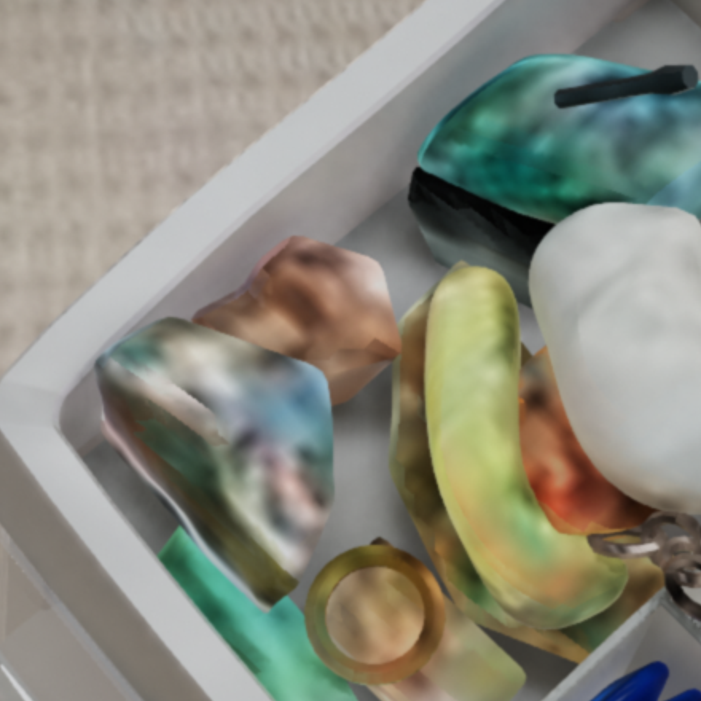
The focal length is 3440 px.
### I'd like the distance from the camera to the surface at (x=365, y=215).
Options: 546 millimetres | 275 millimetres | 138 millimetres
546 millimetres

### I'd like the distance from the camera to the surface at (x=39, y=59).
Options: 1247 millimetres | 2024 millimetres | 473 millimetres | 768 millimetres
768 millimetres

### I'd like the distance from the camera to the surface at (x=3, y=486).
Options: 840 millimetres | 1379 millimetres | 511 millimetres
511 millimetres

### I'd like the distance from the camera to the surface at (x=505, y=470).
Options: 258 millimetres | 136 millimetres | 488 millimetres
488 millimetres

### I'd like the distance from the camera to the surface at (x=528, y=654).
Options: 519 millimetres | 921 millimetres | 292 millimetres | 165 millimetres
519 millimetres

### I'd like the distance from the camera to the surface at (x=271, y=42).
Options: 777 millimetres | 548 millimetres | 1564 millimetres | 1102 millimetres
777 millimetres

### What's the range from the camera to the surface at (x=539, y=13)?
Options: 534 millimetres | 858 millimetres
534 millimetres

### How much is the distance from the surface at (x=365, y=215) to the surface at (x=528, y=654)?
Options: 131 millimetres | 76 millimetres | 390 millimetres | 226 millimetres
76 millimetres

